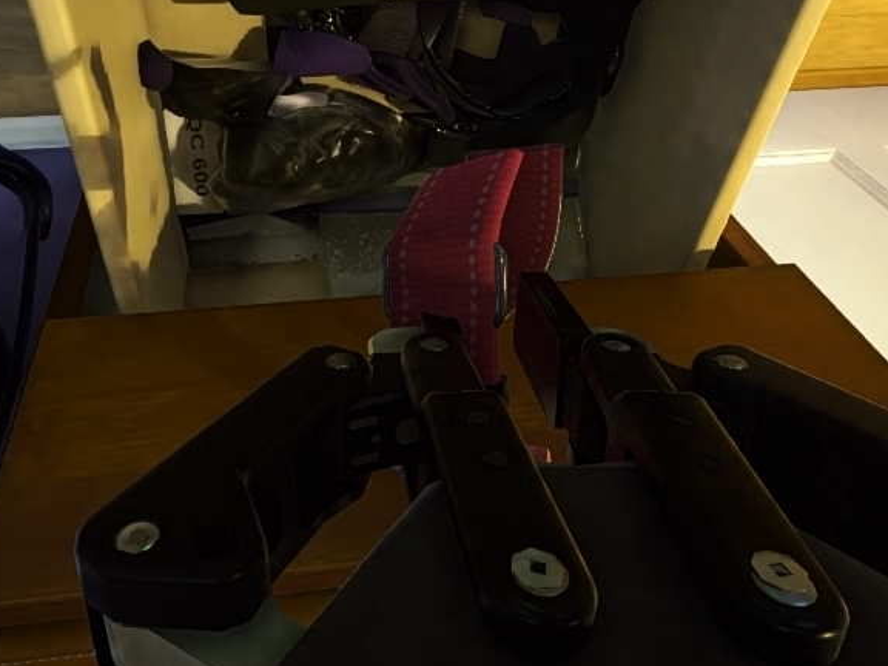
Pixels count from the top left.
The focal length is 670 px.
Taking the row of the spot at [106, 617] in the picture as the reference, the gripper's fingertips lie above it.
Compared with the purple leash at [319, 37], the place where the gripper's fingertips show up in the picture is lower.
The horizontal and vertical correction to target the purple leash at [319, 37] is 5 cm left and 5 cm up.
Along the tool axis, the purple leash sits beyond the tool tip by 24 cm.
